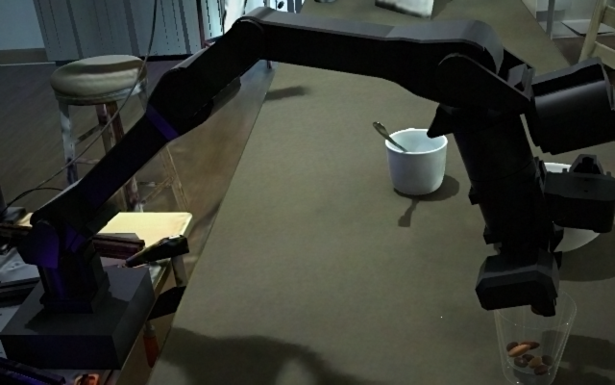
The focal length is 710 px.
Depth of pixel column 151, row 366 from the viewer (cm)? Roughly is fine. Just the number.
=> 111
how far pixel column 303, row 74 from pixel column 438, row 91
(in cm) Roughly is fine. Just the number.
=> 105
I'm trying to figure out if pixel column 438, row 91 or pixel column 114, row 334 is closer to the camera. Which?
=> pixel column 438, row 91
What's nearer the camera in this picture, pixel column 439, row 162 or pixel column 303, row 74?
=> pixel column 439, row 162
